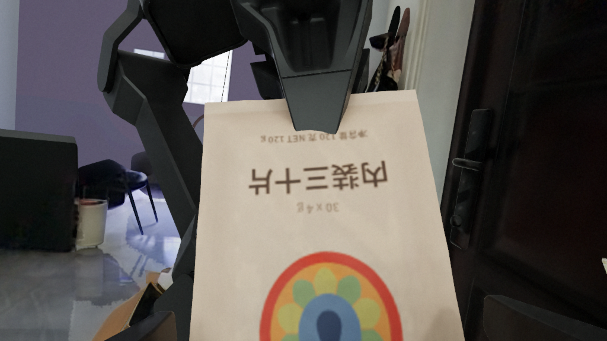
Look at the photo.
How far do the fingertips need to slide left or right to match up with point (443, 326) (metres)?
Right 0.034 meters
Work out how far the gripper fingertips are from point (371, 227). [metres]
~0.033 meters
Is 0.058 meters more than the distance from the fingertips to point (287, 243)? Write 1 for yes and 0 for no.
1
